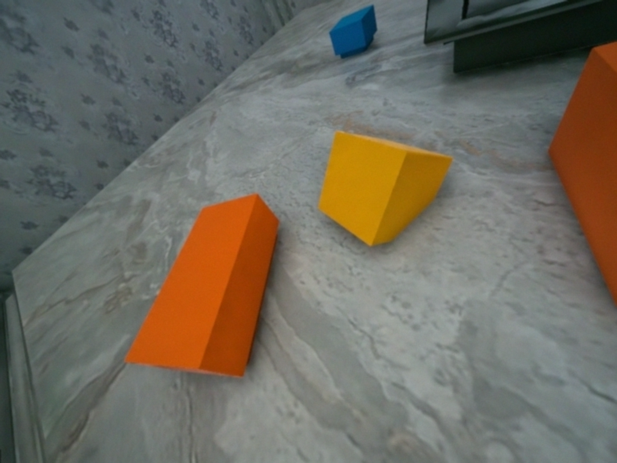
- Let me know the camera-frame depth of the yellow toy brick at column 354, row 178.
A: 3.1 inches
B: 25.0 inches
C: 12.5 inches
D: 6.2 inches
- A
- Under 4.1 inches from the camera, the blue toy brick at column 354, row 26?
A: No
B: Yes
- A
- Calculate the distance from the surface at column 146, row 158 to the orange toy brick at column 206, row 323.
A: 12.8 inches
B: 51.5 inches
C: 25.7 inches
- A
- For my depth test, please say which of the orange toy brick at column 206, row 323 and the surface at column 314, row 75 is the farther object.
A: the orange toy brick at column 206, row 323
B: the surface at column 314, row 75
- B
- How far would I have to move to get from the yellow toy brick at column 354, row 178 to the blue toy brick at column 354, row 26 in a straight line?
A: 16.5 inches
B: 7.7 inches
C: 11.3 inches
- B
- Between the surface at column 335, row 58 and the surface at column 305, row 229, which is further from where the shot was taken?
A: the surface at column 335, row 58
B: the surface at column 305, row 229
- A
